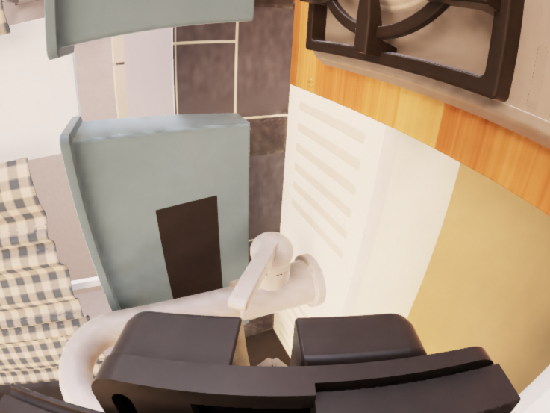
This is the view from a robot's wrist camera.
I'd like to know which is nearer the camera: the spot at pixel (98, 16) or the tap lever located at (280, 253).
The spot at pixel (98, 16)
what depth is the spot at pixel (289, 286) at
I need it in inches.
10.2 inches
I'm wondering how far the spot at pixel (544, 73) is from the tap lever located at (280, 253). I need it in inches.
7.8 inches
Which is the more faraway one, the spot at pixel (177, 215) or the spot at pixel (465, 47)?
The spot at pixel (177, 215)
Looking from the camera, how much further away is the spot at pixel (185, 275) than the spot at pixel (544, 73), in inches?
7.5 inches
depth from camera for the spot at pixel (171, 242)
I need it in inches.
9.4 inches
